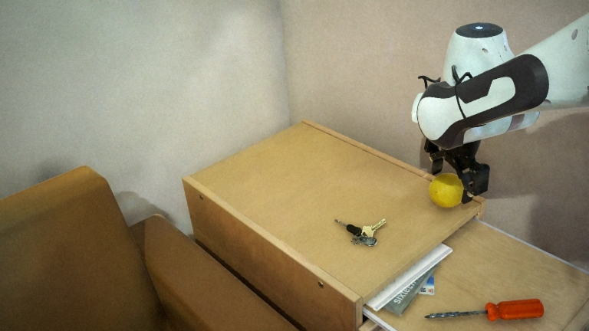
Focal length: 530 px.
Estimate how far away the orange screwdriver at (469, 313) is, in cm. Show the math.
Physical span ≈ 19.0 cm
Opposite edges: (424, 317), (543, 307)
Span in pixels = √((543 - 424)² + (317 - 307)²) = 119 px
Depth = focal length · physical span / span in pixels = 530 · 19.0 / 119 = 84.6 cm
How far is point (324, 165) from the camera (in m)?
1.238
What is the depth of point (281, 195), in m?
1.147
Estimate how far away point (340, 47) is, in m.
1.370
